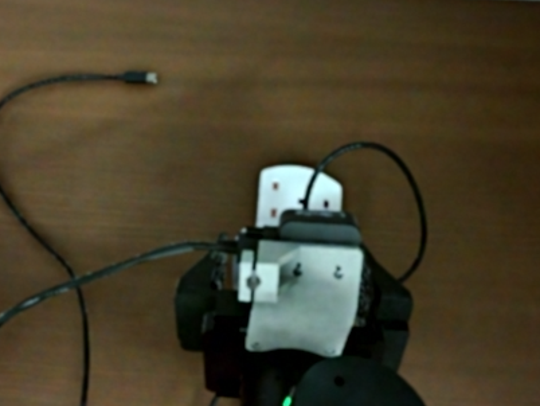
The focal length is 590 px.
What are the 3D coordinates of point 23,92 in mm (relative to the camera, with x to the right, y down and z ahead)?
(-215, -97, 503)

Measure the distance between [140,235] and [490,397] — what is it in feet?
0.96

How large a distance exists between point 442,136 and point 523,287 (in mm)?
136

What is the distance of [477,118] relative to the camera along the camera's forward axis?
0.51 metres

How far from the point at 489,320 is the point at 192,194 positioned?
0.25 m

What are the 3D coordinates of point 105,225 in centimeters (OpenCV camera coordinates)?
(-13.3, 1.8, 47.4)

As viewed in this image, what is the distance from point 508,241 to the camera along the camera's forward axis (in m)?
0.48

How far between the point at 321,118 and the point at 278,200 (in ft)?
0.31

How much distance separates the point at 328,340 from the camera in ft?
1.05

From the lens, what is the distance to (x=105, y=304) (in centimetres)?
45.6

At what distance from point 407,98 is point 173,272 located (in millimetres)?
248

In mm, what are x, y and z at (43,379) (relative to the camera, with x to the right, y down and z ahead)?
(-169, 131, 439)

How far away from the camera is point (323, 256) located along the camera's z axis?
29.8cm

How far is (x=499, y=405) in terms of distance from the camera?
1.474 ft

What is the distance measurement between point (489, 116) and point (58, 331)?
39.6 cm

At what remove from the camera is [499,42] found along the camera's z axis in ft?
1.76

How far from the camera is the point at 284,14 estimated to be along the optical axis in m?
0.54

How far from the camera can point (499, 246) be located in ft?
1.58
